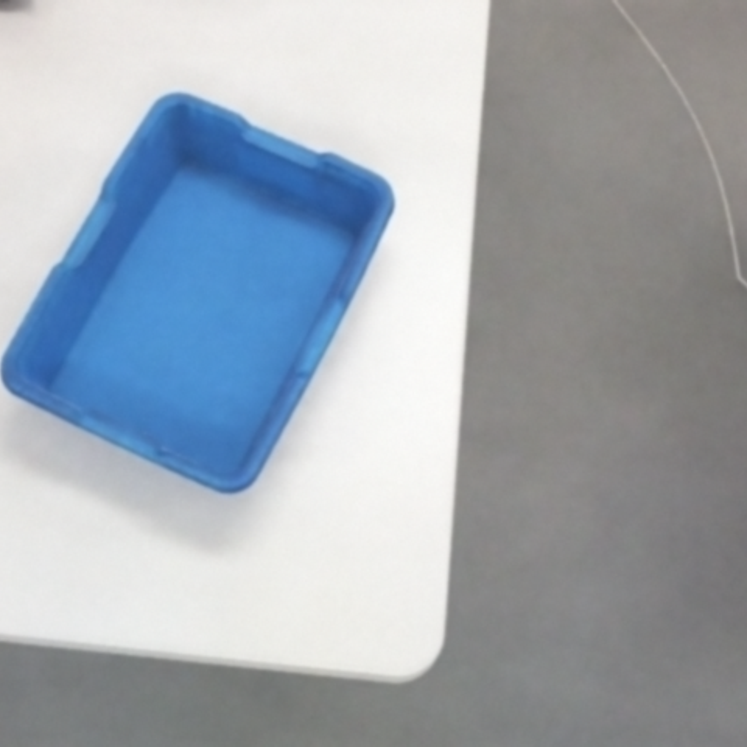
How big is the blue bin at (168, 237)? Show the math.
Physical span ≈ 31.8 cm
Opposite edges: (117, 446), (274, 133)
Span in pixels = √((274 - 117)² + (446 - 133)²) = 350 px
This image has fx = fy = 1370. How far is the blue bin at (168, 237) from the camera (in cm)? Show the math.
Distance from the camera = focal length × physical span / span in pixels = 1370 × 31.8 / 350 = 124.5 cm
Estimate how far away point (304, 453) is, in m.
1.207
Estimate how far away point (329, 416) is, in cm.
122.0
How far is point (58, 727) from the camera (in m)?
1.861
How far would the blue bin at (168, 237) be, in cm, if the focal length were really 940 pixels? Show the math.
Distance from the camera = focal length × physical span / span in pixels = 940 × 31.8 / 350 = 85.4 cm
